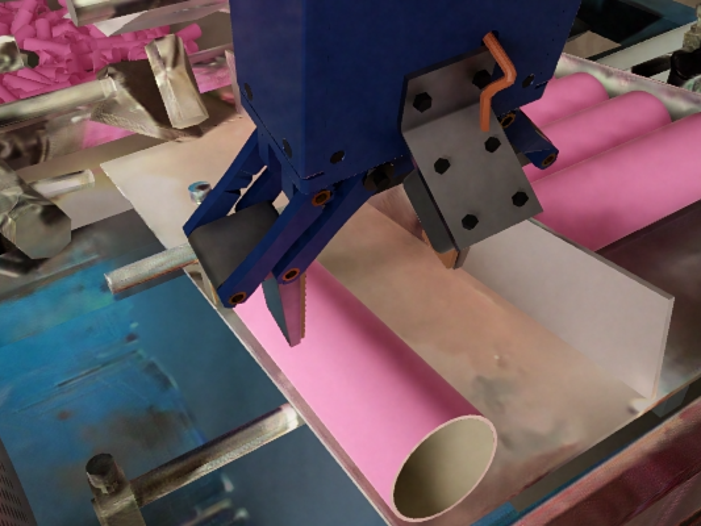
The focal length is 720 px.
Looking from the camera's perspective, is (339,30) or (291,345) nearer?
(339,30)

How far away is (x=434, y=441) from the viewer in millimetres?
328

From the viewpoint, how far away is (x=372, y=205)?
522 mm

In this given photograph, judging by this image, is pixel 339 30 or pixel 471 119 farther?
pixel 471 119

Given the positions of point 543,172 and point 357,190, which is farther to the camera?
point 543,172

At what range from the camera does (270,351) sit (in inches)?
14.21

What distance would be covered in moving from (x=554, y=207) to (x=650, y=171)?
0.073 m

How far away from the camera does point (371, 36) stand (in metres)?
0.156

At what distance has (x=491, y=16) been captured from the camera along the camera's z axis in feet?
0.566

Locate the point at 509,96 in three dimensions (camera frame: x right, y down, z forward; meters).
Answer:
(0.045, -0.047, 0.204)

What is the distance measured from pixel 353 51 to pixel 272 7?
0.064 ft

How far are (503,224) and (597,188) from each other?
253mm

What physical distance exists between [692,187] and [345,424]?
28.1 cm

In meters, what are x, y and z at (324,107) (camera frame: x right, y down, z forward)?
(-0.006, -0.036, 0.166)

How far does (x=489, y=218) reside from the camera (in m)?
0.187

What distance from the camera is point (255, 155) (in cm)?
21.7

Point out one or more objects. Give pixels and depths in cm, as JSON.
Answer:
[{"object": "guide rail", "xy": [521, 268], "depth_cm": 39.4}]

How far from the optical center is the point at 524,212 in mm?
190
